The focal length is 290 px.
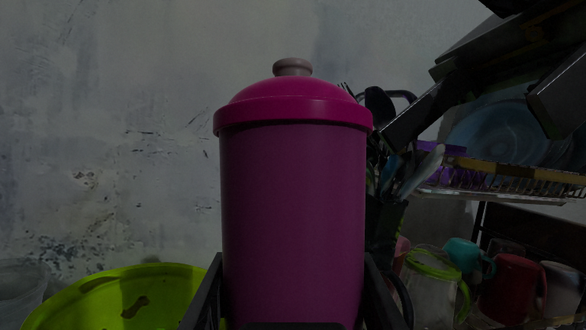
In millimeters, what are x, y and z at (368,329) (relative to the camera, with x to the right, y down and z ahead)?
(33, 71, 124)

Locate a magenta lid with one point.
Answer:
(255, 103)

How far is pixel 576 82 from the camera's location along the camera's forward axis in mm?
102

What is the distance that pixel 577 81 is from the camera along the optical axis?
102 millimetres

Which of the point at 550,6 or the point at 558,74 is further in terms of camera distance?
the point at 550,6

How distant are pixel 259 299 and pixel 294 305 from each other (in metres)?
0.01

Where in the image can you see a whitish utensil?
(420, 177)

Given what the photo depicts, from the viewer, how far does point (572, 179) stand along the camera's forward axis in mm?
409

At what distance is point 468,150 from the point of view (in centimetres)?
56.6

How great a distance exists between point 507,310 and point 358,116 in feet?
1.79

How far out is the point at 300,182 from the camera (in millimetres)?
109

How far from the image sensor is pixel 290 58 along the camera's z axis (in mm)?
138

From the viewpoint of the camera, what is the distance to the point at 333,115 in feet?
0.36

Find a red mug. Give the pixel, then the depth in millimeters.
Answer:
[519, 277], 467 millimeters

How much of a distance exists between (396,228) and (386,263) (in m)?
0.05

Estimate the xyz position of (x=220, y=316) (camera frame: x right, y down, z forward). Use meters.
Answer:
(-0.033, 0.070, 0.133)

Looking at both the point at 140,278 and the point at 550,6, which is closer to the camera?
the point at 550,6

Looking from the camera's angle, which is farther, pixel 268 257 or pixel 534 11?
pixel 534 11

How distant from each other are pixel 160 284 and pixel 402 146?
41.9 centimetres

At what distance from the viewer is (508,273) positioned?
0.48 metres
